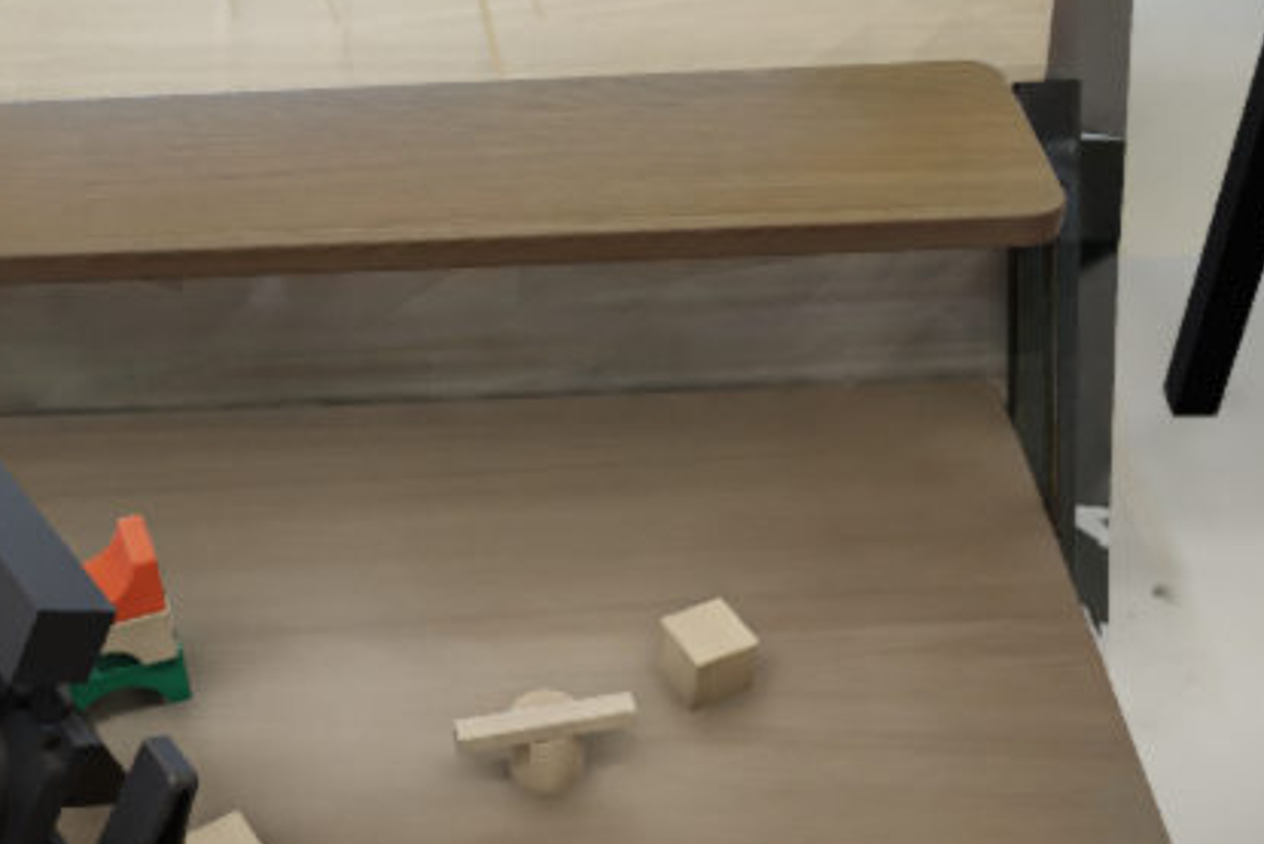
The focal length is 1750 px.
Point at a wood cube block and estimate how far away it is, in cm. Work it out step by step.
Position in the image: (717, 659)
Edges: (690, 610), (724, 698)
Size in pixels = sqrt((724 - 690)^2 + (698 - 610)^2) = 94 px
True size: about 3.9 cm
Depth = focal length * true size / size in pixels = 1750 * 3.9 / 94 = 72.6 cm
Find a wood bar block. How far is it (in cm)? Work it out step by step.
Position in the image: (555, 717)
Edges: (454, 738), (636, 707)
Size in pixels = sqrt((636 - 454)^2 + (738 - 707)^2) = 185 px
True size: about 7.1 cm
Depth = focal length * true size / size in pixels = 1750 * 7.1 / 185 = 67.2 cm
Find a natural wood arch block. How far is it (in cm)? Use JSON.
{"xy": [126, 635], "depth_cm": 70.3}
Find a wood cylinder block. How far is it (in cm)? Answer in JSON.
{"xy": [552, 772], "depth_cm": 68.7}
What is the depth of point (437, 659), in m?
0.755
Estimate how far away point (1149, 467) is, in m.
1.890
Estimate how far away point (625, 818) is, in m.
0.685
